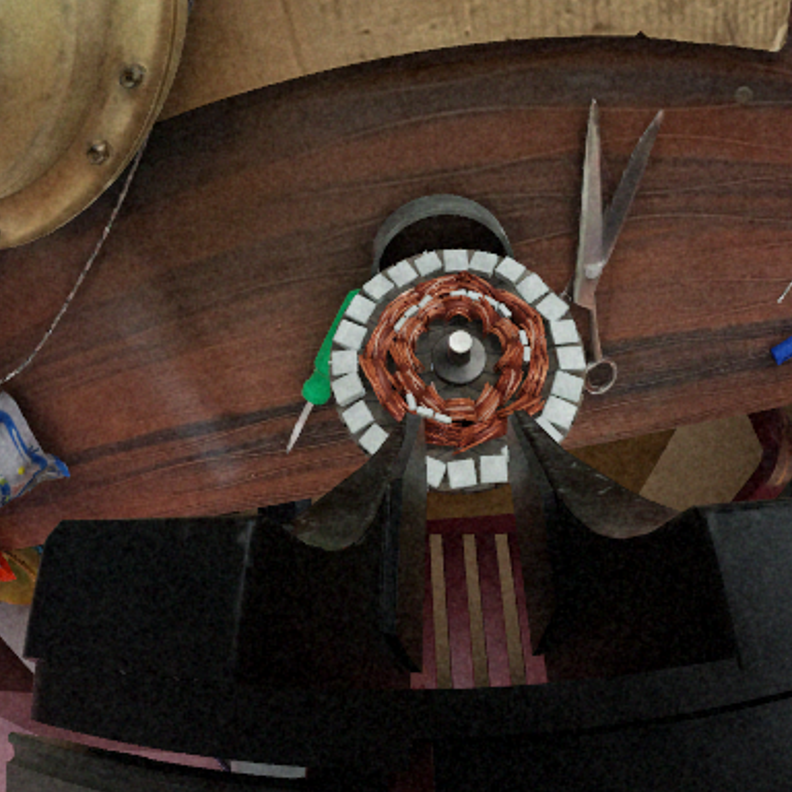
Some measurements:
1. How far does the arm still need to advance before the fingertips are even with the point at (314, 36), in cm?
16 cm along the approach axis.
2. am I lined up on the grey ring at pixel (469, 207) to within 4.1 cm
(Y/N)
Y
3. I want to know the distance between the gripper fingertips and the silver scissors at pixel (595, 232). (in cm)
Roughly 17 cm.
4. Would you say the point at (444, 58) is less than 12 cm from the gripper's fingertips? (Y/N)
N
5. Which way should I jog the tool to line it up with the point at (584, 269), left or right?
Right for the point at (584, 269).
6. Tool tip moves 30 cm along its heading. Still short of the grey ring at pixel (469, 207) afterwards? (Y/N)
N
